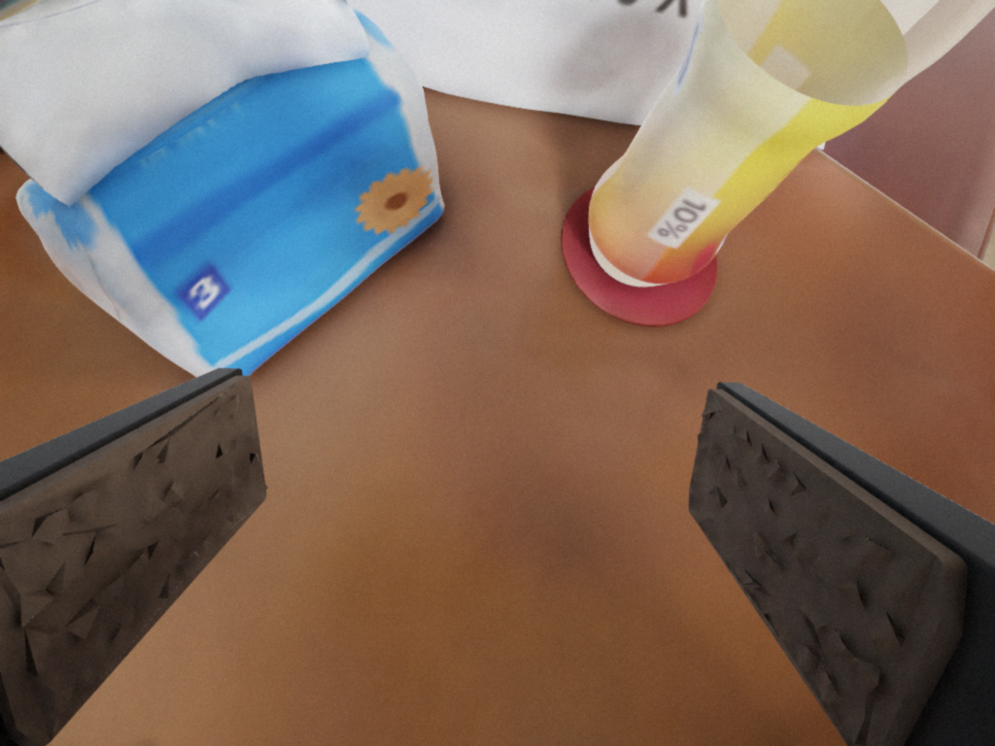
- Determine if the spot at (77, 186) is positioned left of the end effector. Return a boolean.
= true
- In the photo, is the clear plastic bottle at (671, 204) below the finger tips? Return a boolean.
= false
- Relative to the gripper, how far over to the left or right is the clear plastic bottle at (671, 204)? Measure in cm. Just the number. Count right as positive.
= 7.3
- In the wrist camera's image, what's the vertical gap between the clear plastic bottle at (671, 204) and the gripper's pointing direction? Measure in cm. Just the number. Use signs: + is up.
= 4.8
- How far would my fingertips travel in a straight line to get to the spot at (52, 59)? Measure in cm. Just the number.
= 14.0
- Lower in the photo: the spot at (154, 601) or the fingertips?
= the spot at (154, 601)
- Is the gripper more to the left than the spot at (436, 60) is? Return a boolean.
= false
